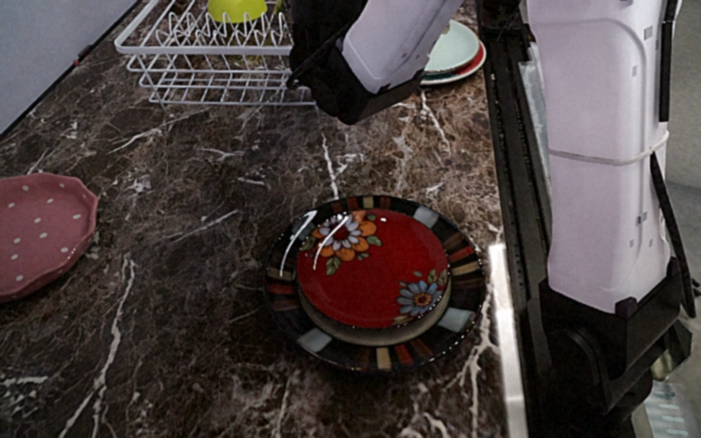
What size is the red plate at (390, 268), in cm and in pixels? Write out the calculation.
Physical size ≈ 15.9 cm
Edge pixels: (295, 269), (449, 269)
Apparent size = 449 − 295 = 154 px
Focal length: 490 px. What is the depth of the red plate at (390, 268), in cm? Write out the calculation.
Depth = focal length × physical size / apparent size = 490 × 15.9 / 154 = 50.6 cm
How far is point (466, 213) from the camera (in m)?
0.592
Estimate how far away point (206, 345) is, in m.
0.474
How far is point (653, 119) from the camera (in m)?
0.259
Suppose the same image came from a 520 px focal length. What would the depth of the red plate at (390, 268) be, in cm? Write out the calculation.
Depth = focal length × physical size / apparent size = 520 × 15.9 / 154 = 53.7 cm
